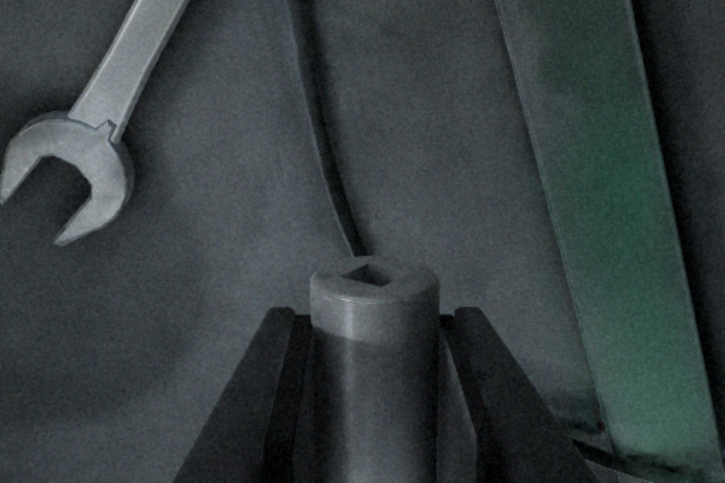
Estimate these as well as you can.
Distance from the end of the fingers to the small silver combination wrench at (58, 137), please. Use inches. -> 4.1 inches
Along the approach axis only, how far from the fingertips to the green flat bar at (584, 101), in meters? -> 0.062 meters
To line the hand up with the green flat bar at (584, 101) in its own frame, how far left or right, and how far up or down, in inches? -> right 1.8 inches / up 1.7 inches
